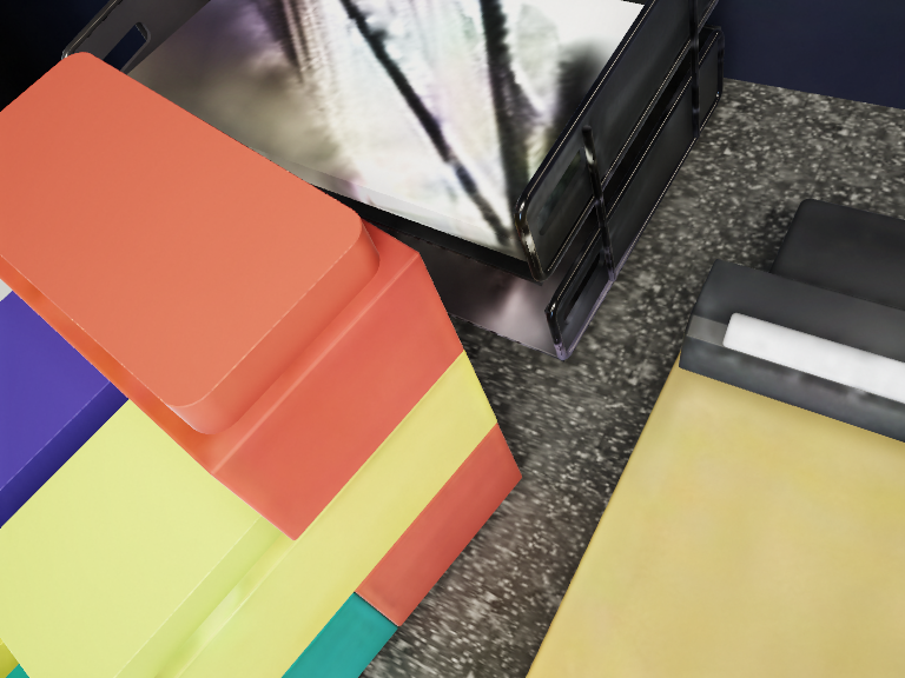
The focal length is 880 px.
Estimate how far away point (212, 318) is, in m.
0.272
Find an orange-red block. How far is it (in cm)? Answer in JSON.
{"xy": [244, 341], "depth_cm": 26.4}
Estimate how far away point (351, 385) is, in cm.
29.8
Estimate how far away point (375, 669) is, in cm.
42.5
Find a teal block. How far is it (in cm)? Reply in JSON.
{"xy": [339, 650], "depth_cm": 39.2}
